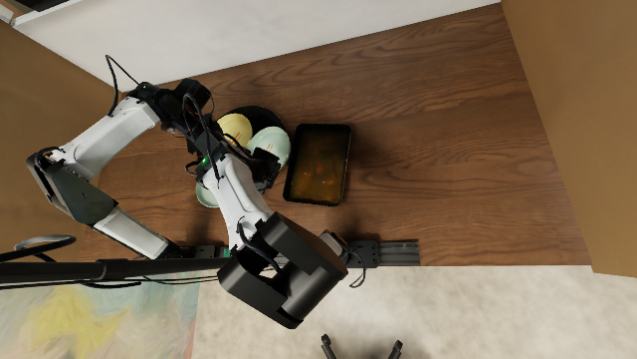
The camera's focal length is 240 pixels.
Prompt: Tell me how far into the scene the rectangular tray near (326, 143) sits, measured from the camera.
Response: 78.6 cm.

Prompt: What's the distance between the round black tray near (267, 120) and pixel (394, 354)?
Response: 120.0 cm.

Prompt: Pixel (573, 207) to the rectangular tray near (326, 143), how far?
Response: 65.1 cm.

